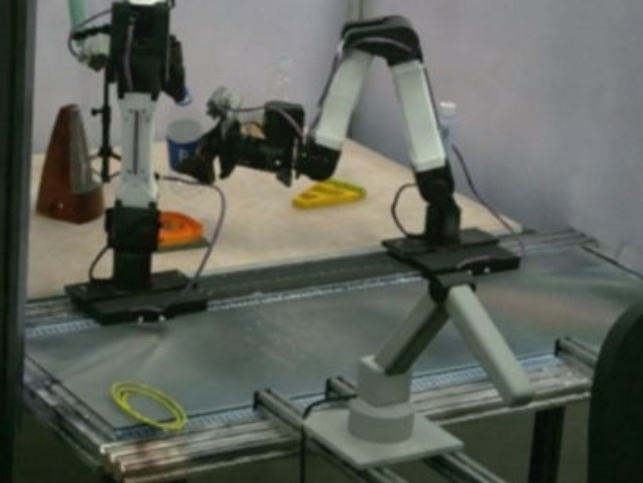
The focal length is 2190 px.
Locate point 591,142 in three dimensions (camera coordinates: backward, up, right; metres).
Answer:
(-3.966, 0.179, 0.488)

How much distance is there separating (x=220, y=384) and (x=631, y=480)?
0.765m

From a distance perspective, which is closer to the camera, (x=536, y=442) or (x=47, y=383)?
(x=47, y=383)

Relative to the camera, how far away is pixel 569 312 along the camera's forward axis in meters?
3.629

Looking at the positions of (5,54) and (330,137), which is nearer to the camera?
(5,54)

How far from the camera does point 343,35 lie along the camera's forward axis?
3.737 m

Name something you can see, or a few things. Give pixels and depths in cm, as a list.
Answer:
- brown metronome [57,154]: 387.1 cm

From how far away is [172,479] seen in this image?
2969 millimetres

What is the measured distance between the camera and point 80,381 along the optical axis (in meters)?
3.199

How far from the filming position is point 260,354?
131.87 inches

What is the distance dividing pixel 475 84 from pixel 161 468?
59.78 inches

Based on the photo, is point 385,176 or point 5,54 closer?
point 5,54

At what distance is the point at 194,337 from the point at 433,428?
1.743 feet

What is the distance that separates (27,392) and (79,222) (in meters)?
0.743

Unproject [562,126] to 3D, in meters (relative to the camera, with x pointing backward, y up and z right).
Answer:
(-4.034, 0.211, 0.442)

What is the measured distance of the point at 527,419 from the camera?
16.849 feet

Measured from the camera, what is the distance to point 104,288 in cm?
349.5

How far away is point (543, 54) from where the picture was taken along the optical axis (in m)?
4.057
